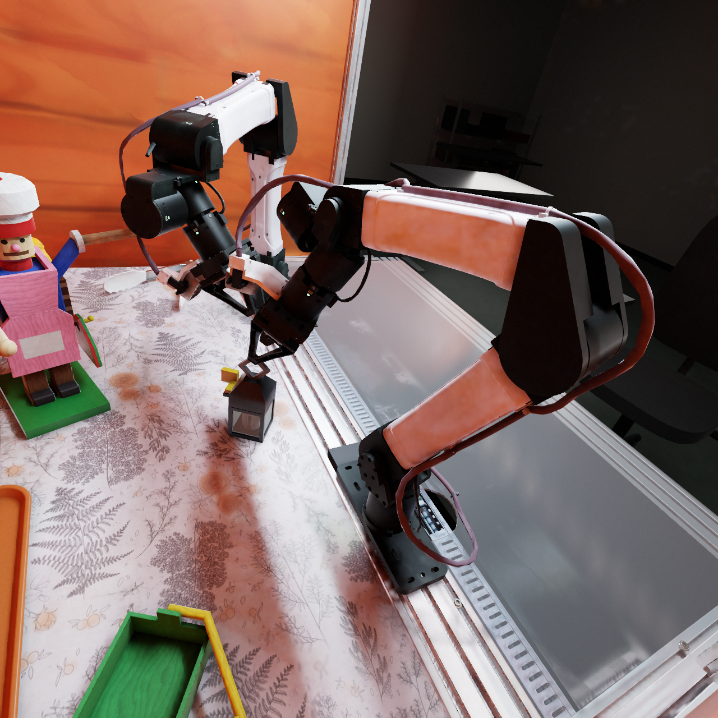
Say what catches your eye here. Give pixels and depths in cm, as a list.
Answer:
- basket (155, 679): 40.3 cm
- lantern (257, 391): 63.1 cm
- toy (33, 320): 56.7 cm

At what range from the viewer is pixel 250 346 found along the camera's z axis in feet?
1.888

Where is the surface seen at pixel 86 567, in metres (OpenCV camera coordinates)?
(-0.304, 0.234, 0.479)

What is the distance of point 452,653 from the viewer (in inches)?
18.45

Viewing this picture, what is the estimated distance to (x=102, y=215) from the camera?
105.5 cm

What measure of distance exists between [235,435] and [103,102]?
81.3 centimetres

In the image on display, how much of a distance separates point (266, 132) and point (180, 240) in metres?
0.533

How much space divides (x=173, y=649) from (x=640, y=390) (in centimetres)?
169.7

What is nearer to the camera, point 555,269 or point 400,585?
point 555,269

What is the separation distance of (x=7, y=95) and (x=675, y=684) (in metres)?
1.447

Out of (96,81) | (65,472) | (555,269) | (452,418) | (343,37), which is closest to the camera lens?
(555,269)

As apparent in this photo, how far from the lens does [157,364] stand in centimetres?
79.0

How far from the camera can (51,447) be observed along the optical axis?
1.970 ft

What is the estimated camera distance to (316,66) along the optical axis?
3.519ft

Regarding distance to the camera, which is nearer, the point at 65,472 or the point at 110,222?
the point at 65,472

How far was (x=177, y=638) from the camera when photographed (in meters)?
0.432

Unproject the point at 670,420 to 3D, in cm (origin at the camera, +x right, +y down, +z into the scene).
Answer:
(105.6, 20.9, 145.5)

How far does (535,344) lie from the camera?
1.024ft
